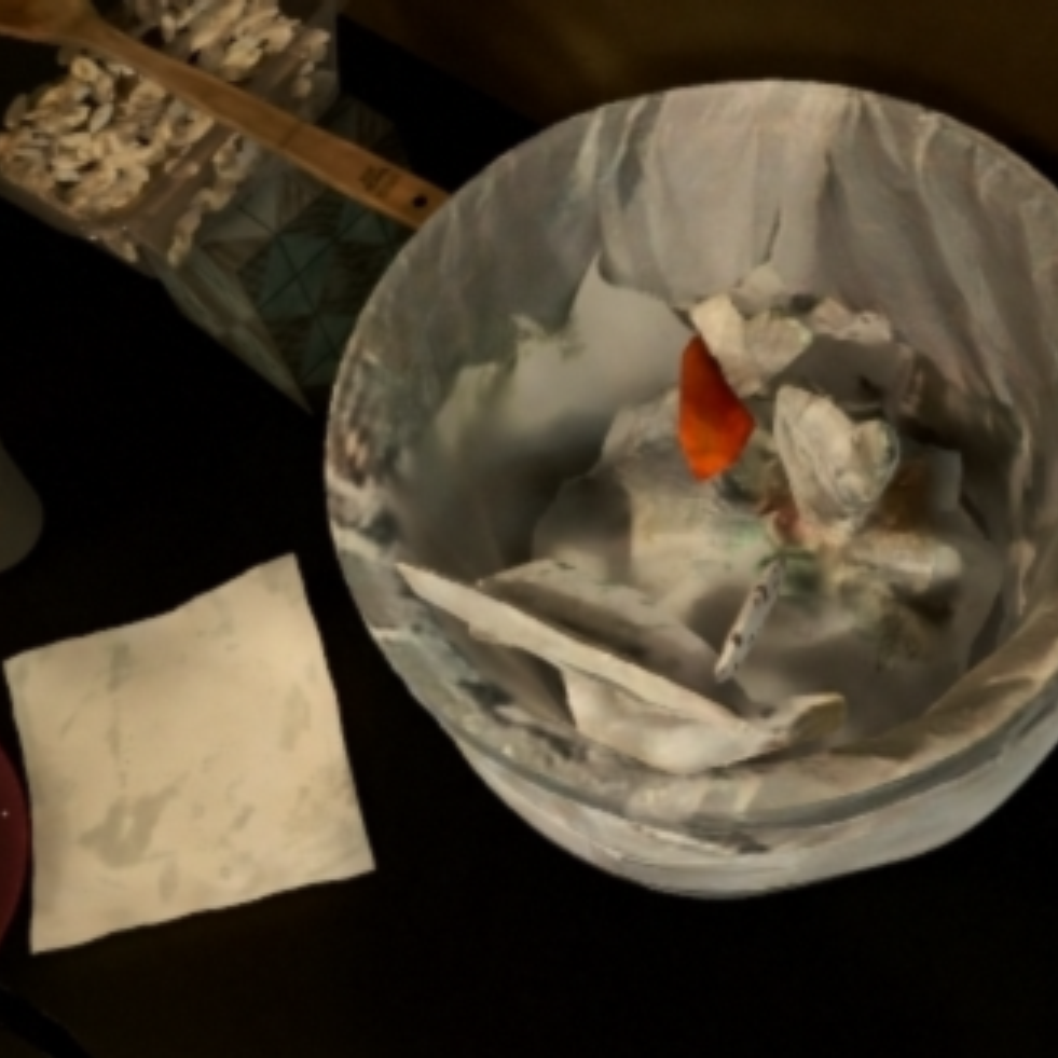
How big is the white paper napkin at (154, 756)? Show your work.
Physical span ≈ 16.1 cm
Opposite edges: (29, 787), (339, 711)
Span in pixels = √((339 − 29)² + (787 − 711)²) = 319 px
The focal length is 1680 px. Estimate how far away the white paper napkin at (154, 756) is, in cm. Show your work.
Distance from the camera = focal length × physical span ÷ span in pixels = 1680 × 16.1 ÷ 319 = 84.8 cm
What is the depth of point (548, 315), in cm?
64.8
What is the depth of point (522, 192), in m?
0.61
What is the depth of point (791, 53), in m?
0.76
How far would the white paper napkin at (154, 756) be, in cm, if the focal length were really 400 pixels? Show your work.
Distance from the camera = focal length × physical span ÷ span in pixels = 400 × 16.1 ÷ 319 = 20.2 cm
